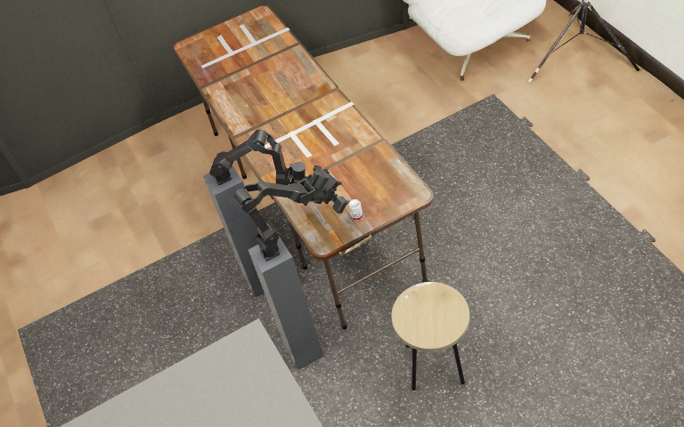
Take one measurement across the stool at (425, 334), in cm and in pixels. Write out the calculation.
Physical size: about 28.3 cm
Edges: (400, 338), (466, 330)
Size in pixels = sqrt((466 - 400)^2 + (338 - 330)^2) = 66 px
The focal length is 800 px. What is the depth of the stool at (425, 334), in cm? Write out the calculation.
Distance from the camera = focal length * physical size / size in pixels = 800 * 28.3 / 66 = 343.0 cm
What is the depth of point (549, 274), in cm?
401.0
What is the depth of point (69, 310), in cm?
427.1
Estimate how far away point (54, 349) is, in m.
4.13
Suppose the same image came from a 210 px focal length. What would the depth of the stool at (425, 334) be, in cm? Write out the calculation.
Distance from the camera = focal length * physical size / size in pixels = 210 * 28.3 / 66 = 90.0 cm
